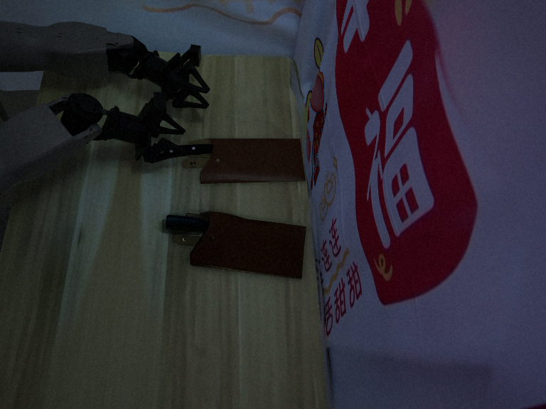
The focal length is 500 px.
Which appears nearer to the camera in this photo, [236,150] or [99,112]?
[99,112]

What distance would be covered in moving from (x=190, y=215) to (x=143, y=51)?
39.8 centimetres

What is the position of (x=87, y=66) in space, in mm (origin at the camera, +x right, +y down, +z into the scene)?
(-404, -301, 1081)

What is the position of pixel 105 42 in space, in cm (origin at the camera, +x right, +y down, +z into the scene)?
(-35.8, -34.6, 106.4)

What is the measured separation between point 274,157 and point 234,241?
0.236 metres

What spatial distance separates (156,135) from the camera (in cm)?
101.0

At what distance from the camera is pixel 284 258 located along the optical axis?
99.3 centimetres

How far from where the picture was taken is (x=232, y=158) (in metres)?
1.096

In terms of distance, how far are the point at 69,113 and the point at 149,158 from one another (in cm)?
17.7

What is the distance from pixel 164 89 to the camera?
42.82 inches

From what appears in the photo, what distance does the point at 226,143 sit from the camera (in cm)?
111.8

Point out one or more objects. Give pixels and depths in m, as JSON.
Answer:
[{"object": "brown leather blade guard", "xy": [287, 163], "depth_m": 1.112}, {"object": "cleaver", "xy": [175, 223], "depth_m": 0.981}]

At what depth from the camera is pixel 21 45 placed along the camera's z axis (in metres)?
1.023

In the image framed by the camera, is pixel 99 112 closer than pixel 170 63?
Yes

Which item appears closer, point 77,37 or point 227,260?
point 227,260

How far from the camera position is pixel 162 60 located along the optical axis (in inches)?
42.80

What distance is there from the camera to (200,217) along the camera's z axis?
3.359 feet

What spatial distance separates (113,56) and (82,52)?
7.0 cm
